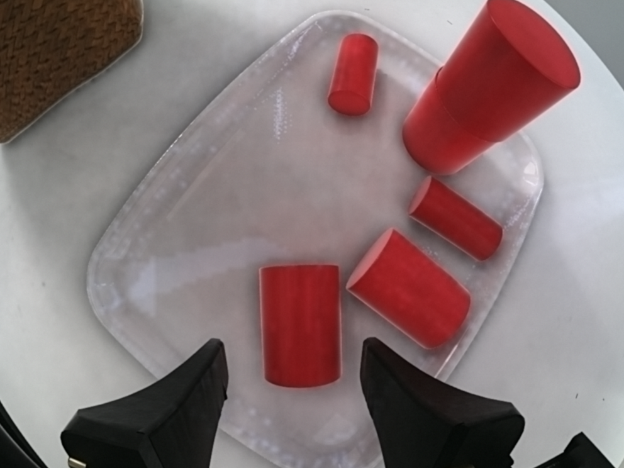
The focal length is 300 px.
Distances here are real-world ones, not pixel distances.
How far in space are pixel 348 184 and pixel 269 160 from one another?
0.044m

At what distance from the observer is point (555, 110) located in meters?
0.188

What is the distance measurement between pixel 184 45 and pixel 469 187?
215 millimetres

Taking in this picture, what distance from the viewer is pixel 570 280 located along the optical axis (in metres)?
0.162

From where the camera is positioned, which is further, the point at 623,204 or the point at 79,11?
the point at 623,204

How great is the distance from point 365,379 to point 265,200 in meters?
0.099

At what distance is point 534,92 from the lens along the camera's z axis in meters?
0.074

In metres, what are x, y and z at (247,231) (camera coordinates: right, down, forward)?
(-0.033, -0.002, 0.150)

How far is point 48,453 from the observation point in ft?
0.373

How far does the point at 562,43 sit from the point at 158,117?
0.214 metres

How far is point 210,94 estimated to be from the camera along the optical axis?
0.165 metres

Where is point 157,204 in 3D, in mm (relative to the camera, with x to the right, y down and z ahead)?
(-84, -17, 147)

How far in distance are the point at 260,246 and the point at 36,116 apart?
0.714ft

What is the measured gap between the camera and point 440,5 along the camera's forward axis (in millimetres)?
198

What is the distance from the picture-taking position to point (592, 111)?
197 millimetres

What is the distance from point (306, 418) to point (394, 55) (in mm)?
231

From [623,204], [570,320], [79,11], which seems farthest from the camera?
[623,204]

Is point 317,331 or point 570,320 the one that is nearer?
point 317,331

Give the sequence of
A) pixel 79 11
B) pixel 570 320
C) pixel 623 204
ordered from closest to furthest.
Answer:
pixel 79 11, pixel 570 320, pixel 623 204

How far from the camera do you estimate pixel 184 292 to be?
14.2 centimetres

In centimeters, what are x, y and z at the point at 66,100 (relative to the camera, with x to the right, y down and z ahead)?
(-18.9, -10.9, 16.1)

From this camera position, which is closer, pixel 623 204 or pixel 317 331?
pixel 317 331

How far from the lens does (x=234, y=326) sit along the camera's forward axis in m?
0.141
